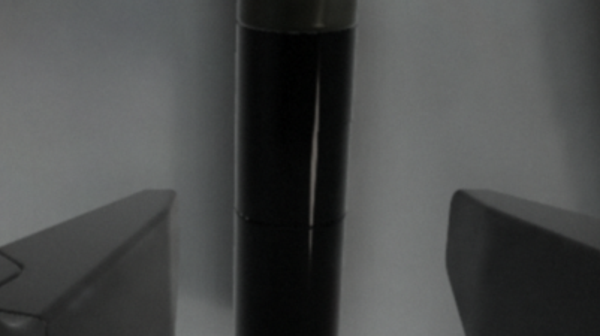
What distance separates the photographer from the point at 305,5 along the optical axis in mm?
117

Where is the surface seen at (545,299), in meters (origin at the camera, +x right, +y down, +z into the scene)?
(0.022, 0.012, 0.076)

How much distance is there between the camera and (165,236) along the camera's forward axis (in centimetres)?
8.2

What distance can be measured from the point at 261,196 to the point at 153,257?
5.1 cm

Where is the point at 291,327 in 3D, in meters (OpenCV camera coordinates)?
(-0.001, 0.026, 0.133)

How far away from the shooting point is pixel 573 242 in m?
0.072

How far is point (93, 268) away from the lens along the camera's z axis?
0.060m

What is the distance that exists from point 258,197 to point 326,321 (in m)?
0.025

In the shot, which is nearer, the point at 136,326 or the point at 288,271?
the point at 136,326

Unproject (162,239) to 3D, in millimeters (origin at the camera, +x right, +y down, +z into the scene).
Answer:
(-14, 7, 81)

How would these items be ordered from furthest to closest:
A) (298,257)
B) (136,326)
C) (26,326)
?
1. (298,257)
2. (136,326)
3. (26,326)

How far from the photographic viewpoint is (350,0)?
0.397 ft

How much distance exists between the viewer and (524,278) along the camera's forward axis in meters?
0.080

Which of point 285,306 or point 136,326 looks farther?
point 285,306

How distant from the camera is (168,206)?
3.39 inches

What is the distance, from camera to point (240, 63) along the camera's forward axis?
125 millimetres

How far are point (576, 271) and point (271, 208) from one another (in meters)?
0.063

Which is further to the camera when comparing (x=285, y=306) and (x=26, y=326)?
(x=285, y=306)

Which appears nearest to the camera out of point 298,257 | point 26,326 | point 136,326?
point 26,326

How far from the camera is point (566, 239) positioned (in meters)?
0.073

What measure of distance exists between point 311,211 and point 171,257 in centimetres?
4.4

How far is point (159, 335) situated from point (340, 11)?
58 mm

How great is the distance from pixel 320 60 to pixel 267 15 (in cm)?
1.0
